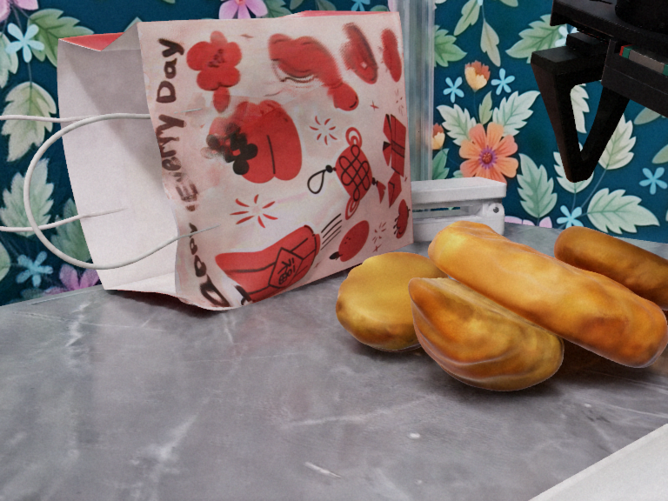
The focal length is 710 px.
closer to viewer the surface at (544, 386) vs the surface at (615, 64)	surface at (615, 64)
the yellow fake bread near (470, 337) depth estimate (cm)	32.5
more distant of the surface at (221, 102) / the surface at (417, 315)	surface at (221, 102)
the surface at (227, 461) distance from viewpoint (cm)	31.3
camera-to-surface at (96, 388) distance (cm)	39.4
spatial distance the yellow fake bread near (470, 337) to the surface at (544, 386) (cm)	8.3
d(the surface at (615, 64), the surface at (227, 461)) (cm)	24.1
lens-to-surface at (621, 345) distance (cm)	35.2
